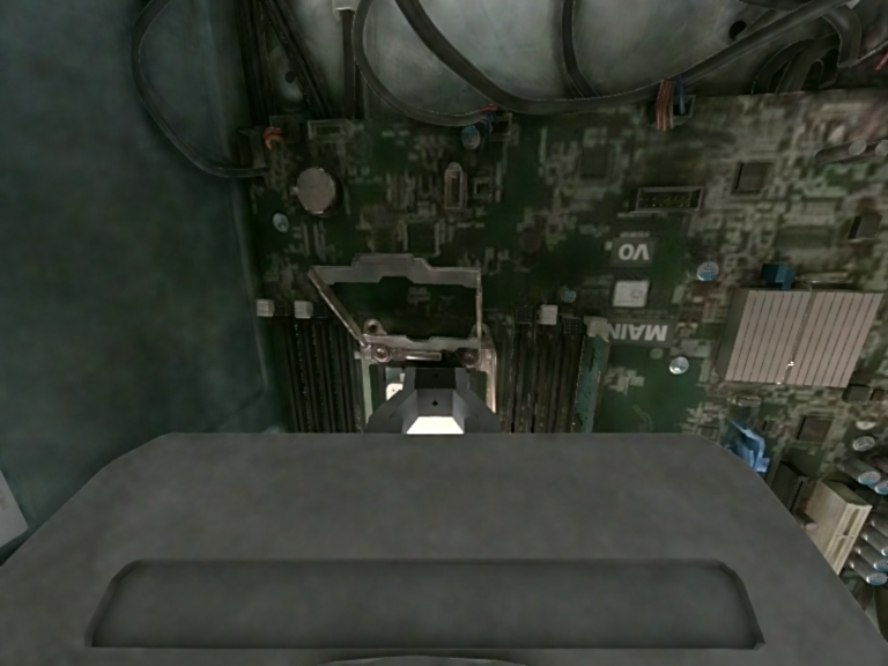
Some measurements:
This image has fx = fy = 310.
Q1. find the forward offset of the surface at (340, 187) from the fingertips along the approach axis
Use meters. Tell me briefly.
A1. Roughly 0.039 m ahead of the tips.

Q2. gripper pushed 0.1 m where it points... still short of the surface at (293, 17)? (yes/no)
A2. No

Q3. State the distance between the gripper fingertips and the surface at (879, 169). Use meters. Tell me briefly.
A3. 0.189 m in a straight line.

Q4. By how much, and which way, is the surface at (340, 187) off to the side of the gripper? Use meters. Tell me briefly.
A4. Should be 0.044 m to the left.

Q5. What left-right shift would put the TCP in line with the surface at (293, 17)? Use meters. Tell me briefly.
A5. It's 0.064 m to the left.

